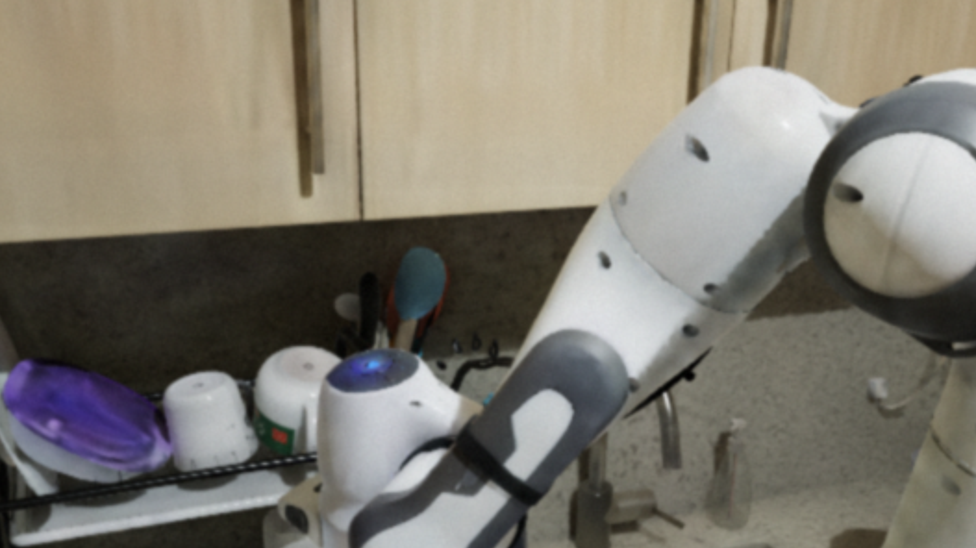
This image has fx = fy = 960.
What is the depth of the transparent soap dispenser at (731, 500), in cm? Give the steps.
Physical size ≈ 12.6 cm
Edge pixels: (729, 529), (736, 453)
Apparent size = √((736 - 729)² + (529 - 453)²) = 76 px
Depth = focal length × physical size / apparent size = 960 × 12.6 / 76 = 159.2 cm
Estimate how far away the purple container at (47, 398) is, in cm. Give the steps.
Physical size ≈ 17.9 cm
Edge pixels: (9, 375), (170, 455)
Apparent size = √((170 - 9)² + (455 - 375)²) = 180 px
Depth = focal length × physical size / apparent size = 960 × 17.9 / 180 = 95.5 cm
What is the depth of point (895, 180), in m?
0.39
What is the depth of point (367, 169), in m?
0.91
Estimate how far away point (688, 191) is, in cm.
50.4
